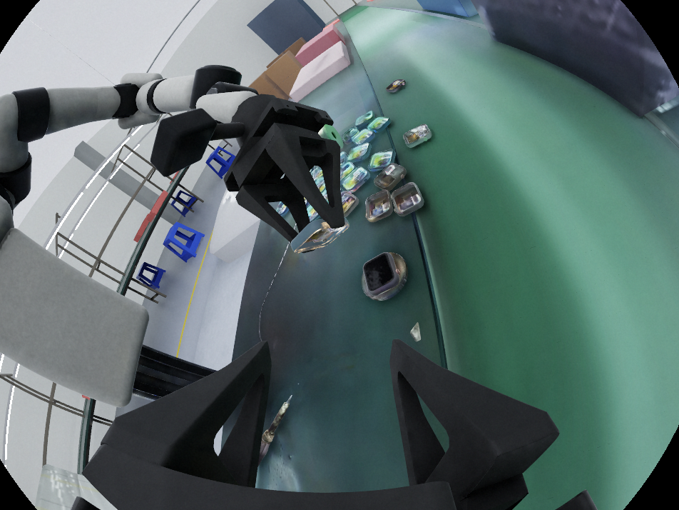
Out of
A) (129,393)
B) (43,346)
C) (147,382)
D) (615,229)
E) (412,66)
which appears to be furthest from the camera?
(412,66)

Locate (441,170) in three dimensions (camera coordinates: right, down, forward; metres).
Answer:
(0.133, -0.109, 0.317)

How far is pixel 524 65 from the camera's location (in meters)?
0.301

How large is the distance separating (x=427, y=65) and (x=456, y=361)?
0.612 metres

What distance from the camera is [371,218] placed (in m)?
0.337

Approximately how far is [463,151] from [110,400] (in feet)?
1.914

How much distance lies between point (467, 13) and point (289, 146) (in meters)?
0.846

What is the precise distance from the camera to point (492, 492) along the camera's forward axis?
0.127ft

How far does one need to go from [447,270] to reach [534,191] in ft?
0.424

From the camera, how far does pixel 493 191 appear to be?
254 mm

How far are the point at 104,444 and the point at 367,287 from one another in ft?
0.864

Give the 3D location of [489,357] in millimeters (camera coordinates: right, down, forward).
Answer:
(124, 83, 184)

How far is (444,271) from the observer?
251 mm

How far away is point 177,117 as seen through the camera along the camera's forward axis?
139 mm

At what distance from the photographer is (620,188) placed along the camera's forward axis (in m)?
0.153

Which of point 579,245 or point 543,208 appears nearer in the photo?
point 579,245

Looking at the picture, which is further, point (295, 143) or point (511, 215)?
point (511, 215)

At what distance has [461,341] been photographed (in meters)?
0.207

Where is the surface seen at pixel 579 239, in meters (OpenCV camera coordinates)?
(0.216, -0.014, 0.171)

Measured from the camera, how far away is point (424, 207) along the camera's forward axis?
307 mm

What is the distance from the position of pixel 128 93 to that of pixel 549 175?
2.154ft

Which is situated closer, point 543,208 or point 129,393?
point 543,208

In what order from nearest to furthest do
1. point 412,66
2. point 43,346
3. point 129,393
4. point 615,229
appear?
point 615,229 < point 43,346 < point 129,393 < point 412,66
